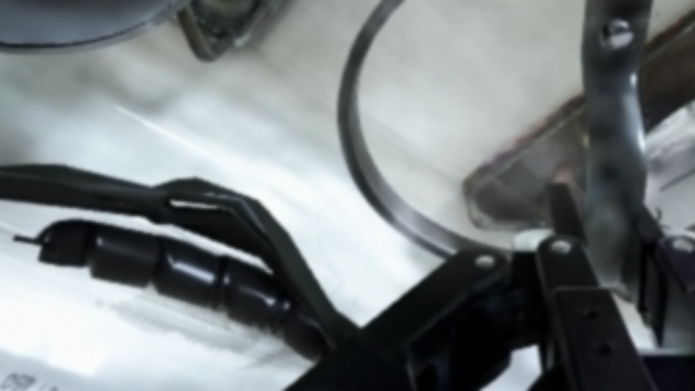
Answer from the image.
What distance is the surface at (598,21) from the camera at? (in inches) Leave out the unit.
5
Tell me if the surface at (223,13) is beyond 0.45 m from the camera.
no
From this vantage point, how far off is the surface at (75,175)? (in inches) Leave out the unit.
5
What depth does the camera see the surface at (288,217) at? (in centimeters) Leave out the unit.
37
